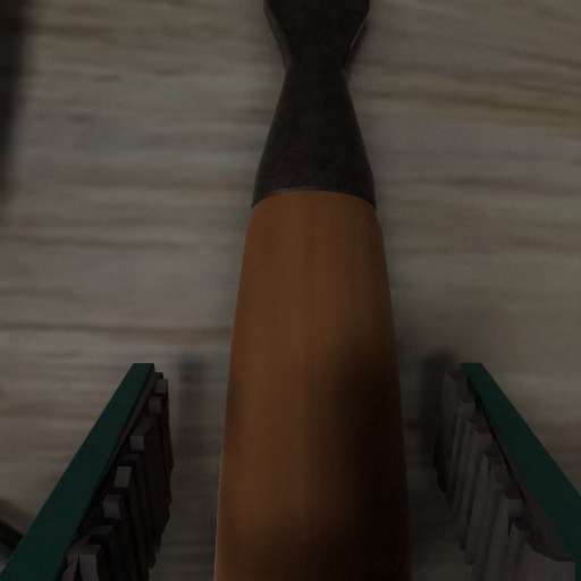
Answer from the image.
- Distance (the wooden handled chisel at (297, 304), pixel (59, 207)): 2.6 inches.
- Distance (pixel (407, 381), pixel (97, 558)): 3.5 inches.
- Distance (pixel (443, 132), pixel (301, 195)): 2.1 inches.
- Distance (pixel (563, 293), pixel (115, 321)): 4.5 inches.
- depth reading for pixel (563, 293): 5.4 inches.
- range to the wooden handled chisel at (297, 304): 3.8 inches.
